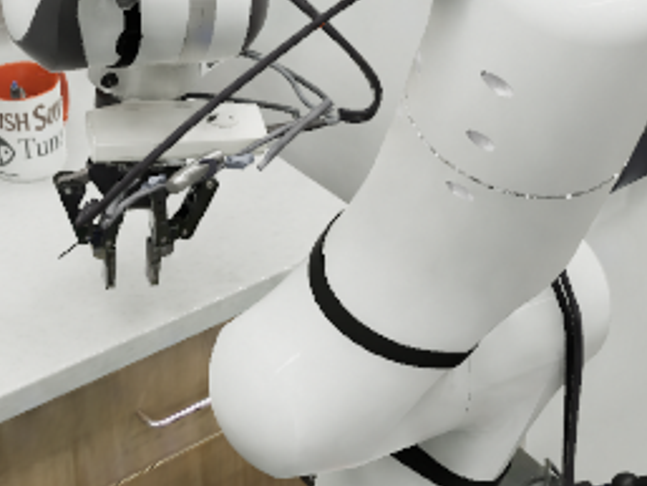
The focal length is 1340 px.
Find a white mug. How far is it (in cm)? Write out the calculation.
Pixel: (41, 119)
Edges: (19, 60), (36, 180)
Span in pixels = √((36 − 19)² + (180 − 60)²) = 121 px
Physical span ≈ 12.7 cm
Distance = focal length × physical span ÷ span in pixels = 1340 × 12.7 ÷ 121 = 140.6 cm
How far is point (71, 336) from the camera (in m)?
1.199
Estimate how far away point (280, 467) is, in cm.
74.5
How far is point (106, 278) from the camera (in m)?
1.145
